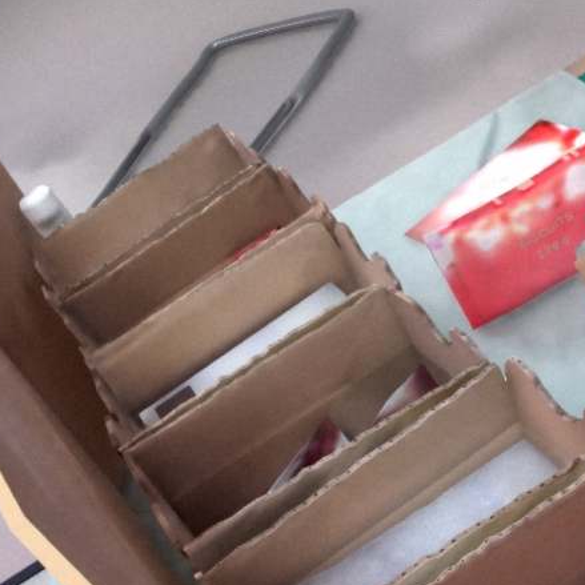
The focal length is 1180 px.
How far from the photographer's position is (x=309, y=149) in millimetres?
2499

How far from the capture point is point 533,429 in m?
0.691

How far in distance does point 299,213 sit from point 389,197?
25.9 centimetres

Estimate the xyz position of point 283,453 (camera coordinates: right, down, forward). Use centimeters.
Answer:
(-0.7, 10.9, 79.8)

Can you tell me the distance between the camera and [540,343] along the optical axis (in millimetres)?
955

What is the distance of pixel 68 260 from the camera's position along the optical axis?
1.065 metres

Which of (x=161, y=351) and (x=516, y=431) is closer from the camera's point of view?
(x=516, y=431)

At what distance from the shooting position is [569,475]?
1.921 ft

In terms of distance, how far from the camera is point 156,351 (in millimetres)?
872

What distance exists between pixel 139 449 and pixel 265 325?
172mm

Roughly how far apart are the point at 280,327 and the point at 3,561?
1.210 meters

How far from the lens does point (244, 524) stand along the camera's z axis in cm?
66.7

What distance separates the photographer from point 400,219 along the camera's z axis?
3.864ft

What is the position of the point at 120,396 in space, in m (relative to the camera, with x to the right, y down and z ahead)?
(-0.129, 0.078, 0.878)

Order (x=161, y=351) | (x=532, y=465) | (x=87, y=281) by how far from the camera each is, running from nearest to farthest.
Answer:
(x=532, y=465), (x=161, y=351), (x=87, y=281)

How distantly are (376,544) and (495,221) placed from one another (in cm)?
35.1
